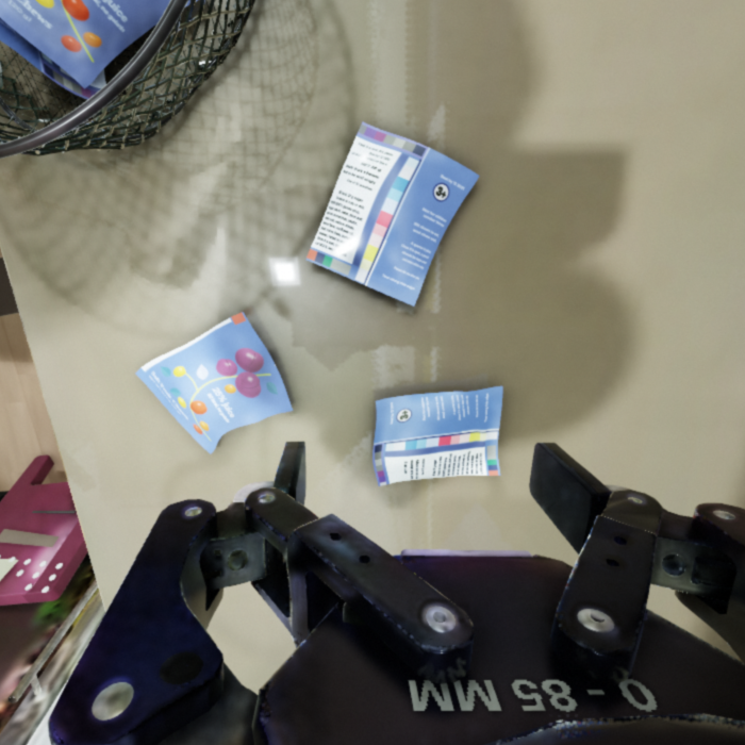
- What translation, sideways and vertical only, points the jaws at the packet at <415, 209>?
- right 1.0 cm and up 10.0 cm
- how much do i slide the jaws over and up or down so they're lined up on pixel <733, 379>
- right 21.3 cm and up 0.4 cm
- tell me up or down in the wrist image to point at pixel <291, 290>
- up
- Should you shift left or right to be lined up with pixel <291, 290>?
- left
- Along the approach axis, how far is the packet at <415, 209> ahead of the jaws?
- ~7.8 cm
